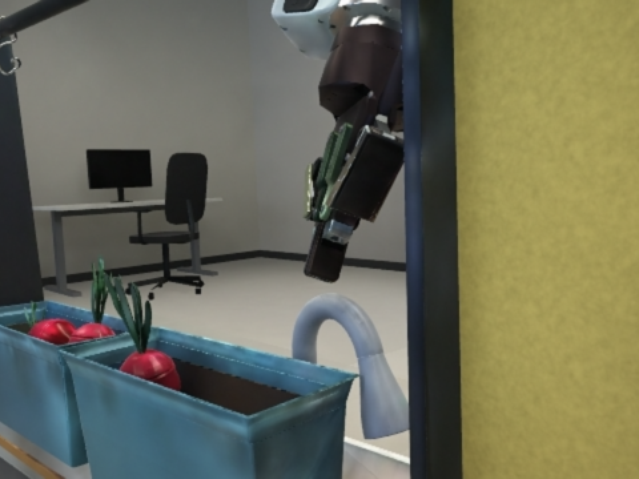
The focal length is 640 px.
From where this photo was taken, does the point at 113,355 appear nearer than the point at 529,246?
No

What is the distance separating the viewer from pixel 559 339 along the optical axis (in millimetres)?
318

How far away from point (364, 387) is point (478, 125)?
201mm

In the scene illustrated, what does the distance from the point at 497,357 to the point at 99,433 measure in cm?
35.6

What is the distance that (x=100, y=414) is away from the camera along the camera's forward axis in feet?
1.752

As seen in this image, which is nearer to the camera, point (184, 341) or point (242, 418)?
point (242, 418)

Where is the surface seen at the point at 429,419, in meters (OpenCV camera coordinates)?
(0.059, 0.097, 0.343)

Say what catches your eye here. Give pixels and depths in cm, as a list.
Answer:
- sink faucet (369, 351): 44.8 cm
- red toy radish (165, 373): 53.0 cm

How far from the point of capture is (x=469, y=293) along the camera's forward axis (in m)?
0.355

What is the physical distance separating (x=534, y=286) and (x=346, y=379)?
162 mm

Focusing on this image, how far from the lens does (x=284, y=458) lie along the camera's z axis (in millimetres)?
410

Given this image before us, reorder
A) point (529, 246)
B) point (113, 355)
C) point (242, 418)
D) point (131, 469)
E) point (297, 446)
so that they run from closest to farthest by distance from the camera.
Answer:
point (529, 246) → point (242, 418) → point (297, 446) → point (131, 469) → point (113, 355)

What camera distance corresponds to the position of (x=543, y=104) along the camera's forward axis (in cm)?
31.4

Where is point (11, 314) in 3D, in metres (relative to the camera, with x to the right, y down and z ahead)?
(-0.370, 0.090, 0.781)

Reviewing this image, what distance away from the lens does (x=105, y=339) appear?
0.589m

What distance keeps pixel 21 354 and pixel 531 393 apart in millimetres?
512

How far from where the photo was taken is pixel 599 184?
297 mm

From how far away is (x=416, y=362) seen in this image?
0.343 metres
